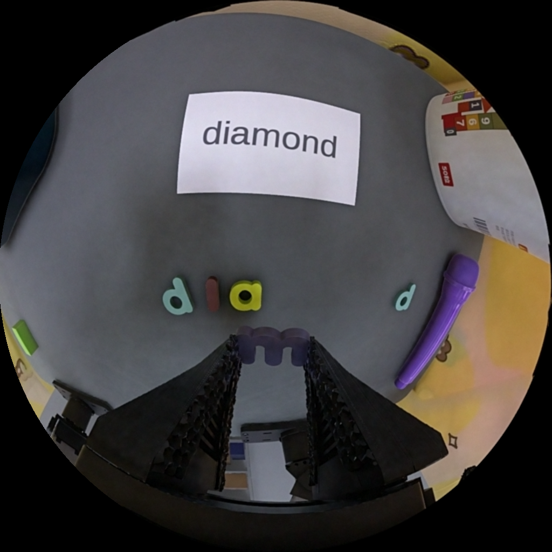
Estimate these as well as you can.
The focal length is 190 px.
### Now determine: the yellow letter at (255,305) or the white word card at (296,137), which is farther from the camera?
the yellow letter

### Now determine: the surface at (123,126) or the purple toy at (459,288), which is farther from the camera?
the purple toy at (459,288)

### Now determine: the surface at (423,143) or the surface at (380,399), which is farther from the camera?
the surface at (423,143)

